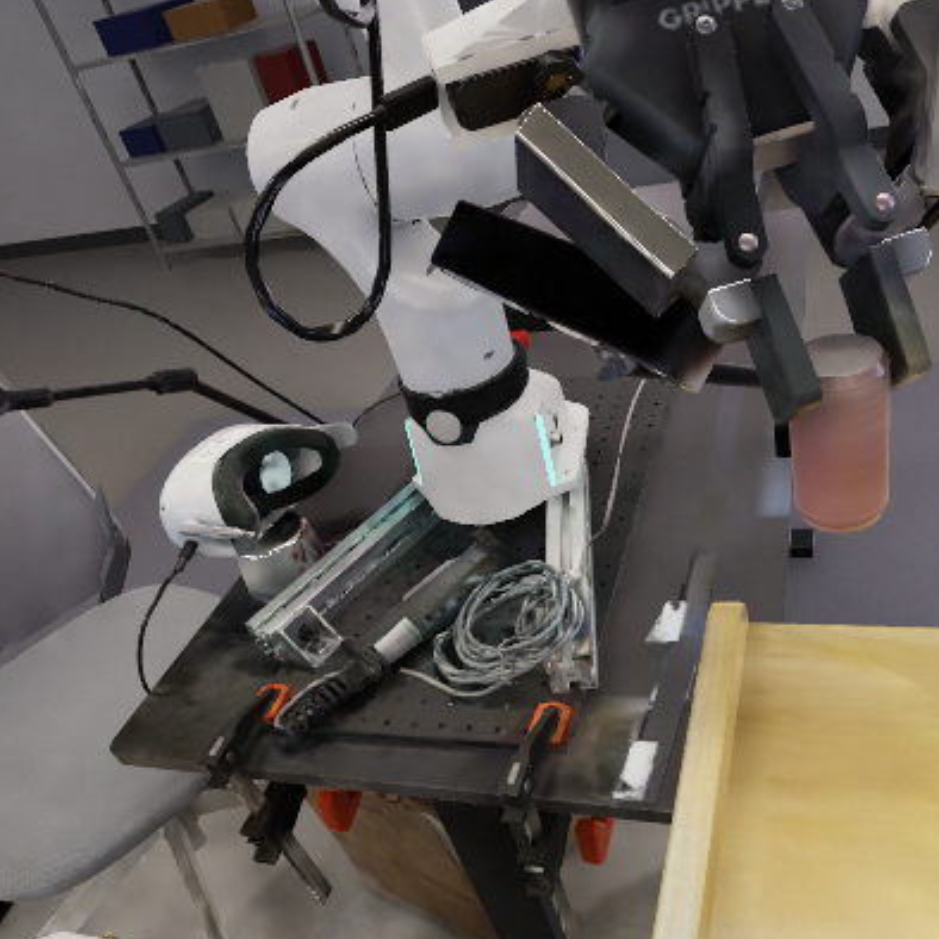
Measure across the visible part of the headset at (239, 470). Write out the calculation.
Real size ≈ 11.1 cm
Opposite edges: (210, 438), (280, 516)
Apparent size = √((280 − 210)² + (516 − 438)²) = 105 px
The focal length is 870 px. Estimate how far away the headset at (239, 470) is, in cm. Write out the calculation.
Depth = focal length × real size ÷ apparent size = 870 × 11.1 ÷ 105 = 92.0 cm
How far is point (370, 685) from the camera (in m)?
0.771
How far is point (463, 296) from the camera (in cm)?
74.0
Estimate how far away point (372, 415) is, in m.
1.215
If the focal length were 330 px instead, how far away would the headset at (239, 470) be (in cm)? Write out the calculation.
Depth = focal length × real size ÷ apparent size = 330 × 11.1 ÷ 105 = 34.9 cm
